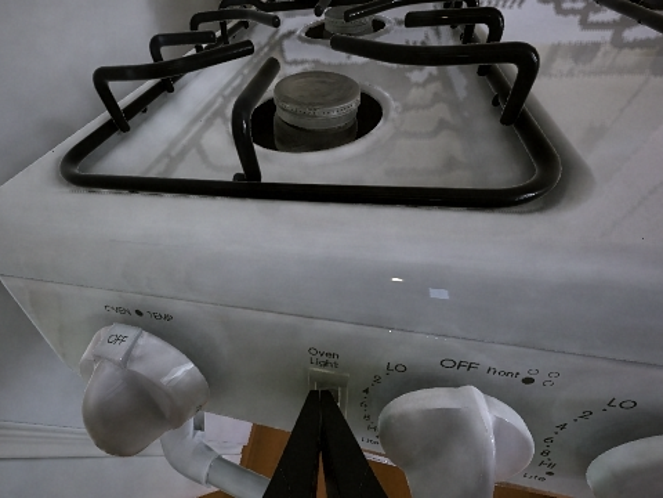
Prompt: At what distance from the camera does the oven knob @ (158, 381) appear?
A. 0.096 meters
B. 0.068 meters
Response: A. 0.096 meters

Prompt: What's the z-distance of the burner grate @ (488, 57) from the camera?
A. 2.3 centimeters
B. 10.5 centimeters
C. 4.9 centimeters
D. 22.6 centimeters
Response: B. 10.5 centimeters

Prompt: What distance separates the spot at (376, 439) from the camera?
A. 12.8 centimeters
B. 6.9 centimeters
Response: A. 12.8 centimeters

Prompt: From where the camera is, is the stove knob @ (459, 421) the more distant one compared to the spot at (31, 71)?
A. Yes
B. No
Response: B. No

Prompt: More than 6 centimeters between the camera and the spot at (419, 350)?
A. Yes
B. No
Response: A. Yes

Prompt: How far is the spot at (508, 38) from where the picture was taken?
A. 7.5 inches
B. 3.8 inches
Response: A. 7.5 inches

